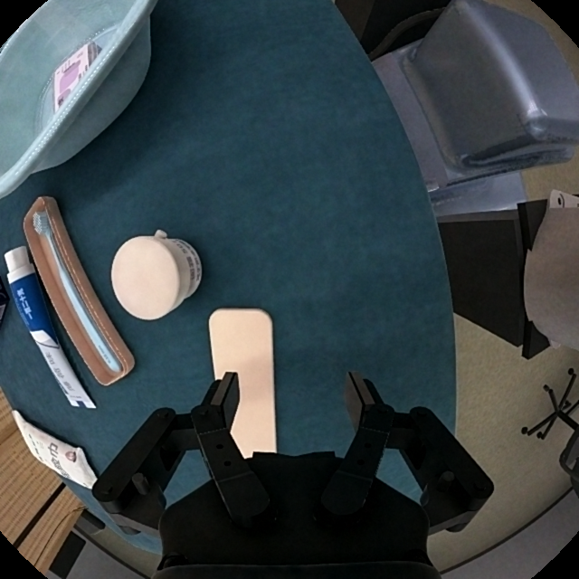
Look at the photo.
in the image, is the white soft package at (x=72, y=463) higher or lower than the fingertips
Lower.
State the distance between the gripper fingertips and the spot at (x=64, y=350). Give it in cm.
About 26.6 centimetres.
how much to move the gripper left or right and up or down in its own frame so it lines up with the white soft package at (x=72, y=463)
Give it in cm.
31.9 centimetres to the left and 20.6 centimetres down.
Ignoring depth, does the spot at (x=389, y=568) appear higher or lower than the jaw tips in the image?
Lower.
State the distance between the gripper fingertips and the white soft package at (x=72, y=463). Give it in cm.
About 38.1 centimetres.
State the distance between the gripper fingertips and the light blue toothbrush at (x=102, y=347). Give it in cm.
About 18.4 centimetres.
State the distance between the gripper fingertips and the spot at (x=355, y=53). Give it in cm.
About 26.7 centimetres.
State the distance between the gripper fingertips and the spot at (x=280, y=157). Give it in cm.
About 15.8 centimetres.
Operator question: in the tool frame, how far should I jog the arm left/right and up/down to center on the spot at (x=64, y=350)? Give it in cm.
25.8 centimetres to the left and 2.2 centimetres down.
